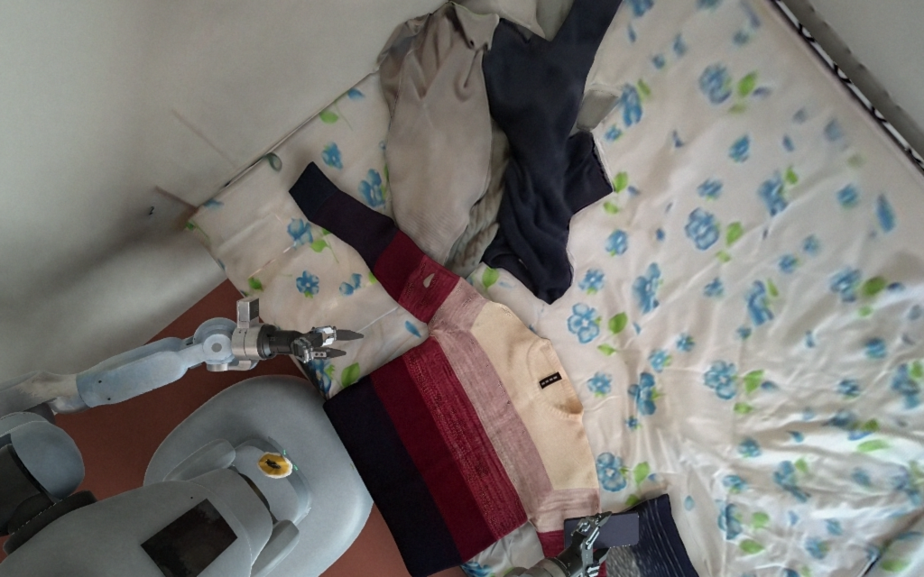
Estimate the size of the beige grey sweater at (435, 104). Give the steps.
Physical span ~ 58.9 cm
Edge pixels: (426, 254), (441, 6)
Span in pixels = sqrt((441 - 426)**2 + (254 - 6)**2) = 248 px
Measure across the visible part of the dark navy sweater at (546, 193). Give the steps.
Physical span ~ 64.8 cm
Edge pixels: (541, 300), (555, 36)
Span in pixels = sqrt((555 - 541)**2 + (300 - 36)**2) = 264 px
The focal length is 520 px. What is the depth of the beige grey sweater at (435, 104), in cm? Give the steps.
Depth = focal length * physical span / span in pixels = 520 * 58.9 / 248 = 123.5 cm
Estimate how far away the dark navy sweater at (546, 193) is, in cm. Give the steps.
Depth = focal length * physical span / span in pixels = 520 * 64.8 / 264 = 127.6 cm
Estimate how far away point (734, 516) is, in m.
1.25
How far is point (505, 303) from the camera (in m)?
1.27
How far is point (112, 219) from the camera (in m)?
1.03
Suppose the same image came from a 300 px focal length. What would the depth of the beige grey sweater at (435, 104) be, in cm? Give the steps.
Depth = focal length * physical span / span in pixels = 300 * 58.9 / 248 = 71.2 cm
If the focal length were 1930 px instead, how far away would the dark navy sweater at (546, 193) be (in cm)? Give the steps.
Depth = focal length * physical span / span in pixels = 1930 * 64.8 / 264 = 473.7 cm
